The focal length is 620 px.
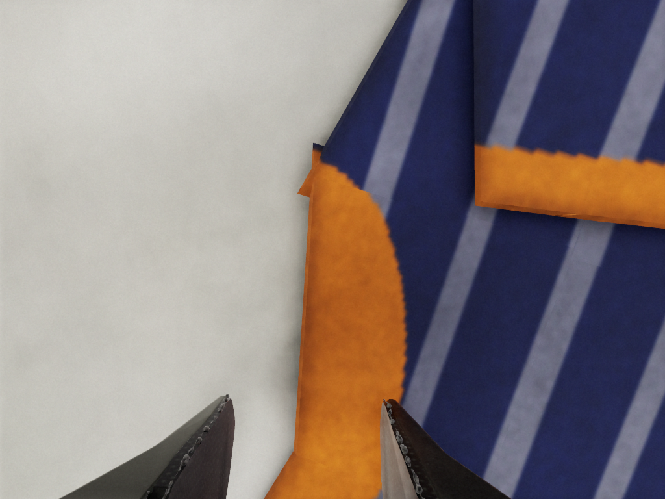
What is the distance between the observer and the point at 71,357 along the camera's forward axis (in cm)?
17.7

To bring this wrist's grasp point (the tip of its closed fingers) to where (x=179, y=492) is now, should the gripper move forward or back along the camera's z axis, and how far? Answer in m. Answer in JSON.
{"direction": "back", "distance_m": 0.045}

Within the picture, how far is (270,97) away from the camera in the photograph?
0.16 meters

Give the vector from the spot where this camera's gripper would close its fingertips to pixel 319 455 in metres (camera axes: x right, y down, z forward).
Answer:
(0.003, 0.024, 0.026)

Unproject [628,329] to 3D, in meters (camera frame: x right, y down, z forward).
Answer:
(0.072, 0.019, 0.152)

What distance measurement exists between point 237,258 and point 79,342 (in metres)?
0.05

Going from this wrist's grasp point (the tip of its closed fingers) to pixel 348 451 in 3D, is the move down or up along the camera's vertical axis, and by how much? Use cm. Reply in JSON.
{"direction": "down", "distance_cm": 2.2}

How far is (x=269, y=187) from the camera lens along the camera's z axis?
6.46 inches

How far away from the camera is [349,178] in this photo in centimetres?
15.6

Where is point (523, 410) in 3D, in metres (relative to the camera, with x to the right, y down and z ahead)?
(0.049, 0.041, 0.157)

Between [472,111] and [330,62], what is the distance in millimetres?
38

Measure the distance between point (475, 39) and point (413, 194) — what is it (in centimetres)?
3.9

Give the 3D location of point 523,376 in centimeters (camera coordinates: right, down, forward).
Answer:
(4.8, 3.2, 15.6)

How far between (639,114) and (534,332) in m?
0.06

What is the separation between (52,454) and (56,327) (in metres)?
0.04

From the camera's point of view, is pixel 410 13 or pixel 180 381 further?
pixel 180 381

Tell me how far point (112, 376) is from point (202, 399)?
1.06 inches

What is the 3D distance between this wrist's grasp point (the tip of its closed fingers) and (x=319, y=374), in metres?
0.02

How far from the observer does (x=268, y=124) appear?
6.38 inches

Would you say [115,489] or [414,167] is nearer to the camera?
[115,489]

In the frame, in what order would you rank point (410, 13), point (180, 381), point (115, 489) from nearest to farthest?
point (115, 489) < point (410, 13) < point (180, 381)

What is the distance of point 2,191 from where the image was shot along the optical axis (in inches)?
6.83

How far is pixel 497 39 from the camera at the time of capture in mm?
144

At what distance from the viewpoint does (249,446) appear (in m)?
0.17

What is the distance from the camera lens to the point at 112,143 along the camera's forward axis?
0.17m

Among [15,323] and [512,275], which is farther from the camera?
[15,323]

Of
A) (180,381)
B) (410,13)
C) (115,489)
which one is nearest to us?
(115,489)
